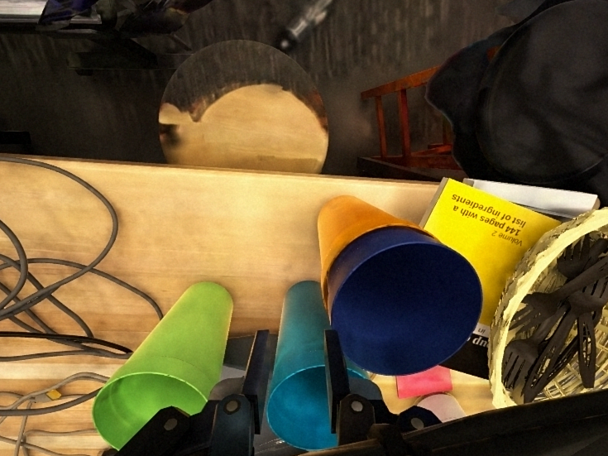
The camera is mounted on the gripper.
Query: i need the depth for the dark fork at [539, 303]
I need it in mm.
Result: Approx. 271mm.
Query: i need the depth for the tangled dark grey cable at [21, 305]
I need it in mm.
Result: Approx. 260mm.
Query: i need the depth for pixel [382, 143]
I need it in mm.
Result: Approx. 1081mm.
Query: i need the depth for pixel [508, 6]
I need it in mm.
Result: Approx. 538mm.
